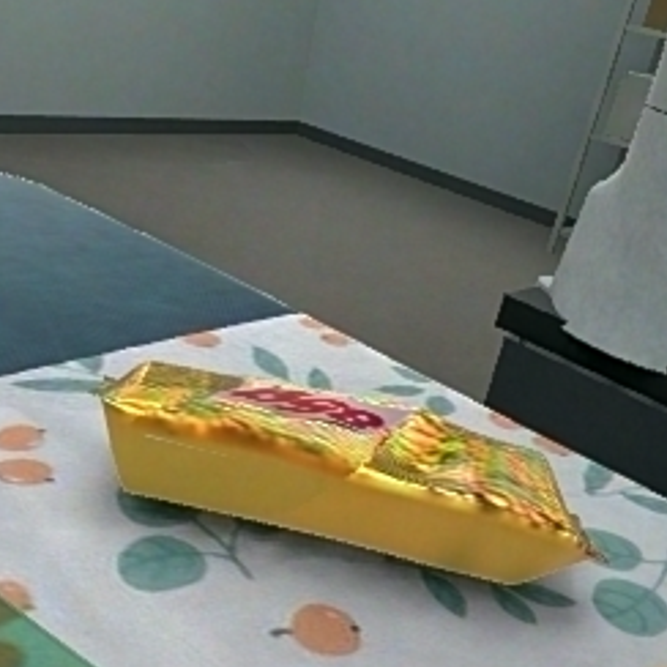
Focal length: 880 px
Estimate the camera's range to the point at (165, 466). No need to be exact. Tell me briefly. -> Looks like 12in.
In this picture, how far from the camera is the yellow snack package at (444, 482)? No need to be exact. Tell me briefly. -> It's 12in away.
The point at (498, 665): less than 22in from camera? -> yes
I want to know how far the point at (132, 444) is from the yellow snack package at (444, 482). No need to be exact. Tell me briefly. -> I'd say 4in.
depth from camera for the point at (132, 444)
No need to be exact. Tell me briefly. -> 12in.
